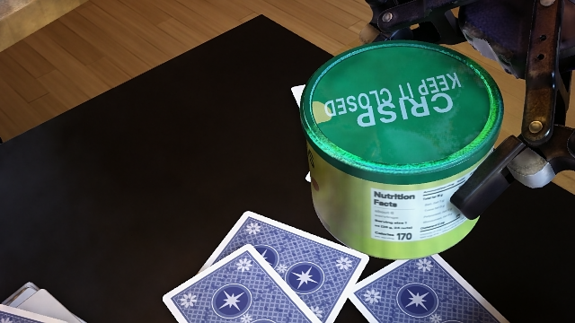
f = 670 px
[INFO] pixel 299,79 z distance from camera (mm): 547
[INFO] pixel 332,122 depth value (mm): 287
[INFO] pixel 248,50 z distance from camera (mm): 581
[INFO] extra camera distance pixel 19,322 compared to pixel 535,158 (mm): 107
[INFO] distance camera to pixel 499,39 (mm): 296
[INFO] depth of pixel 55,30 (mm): 1994
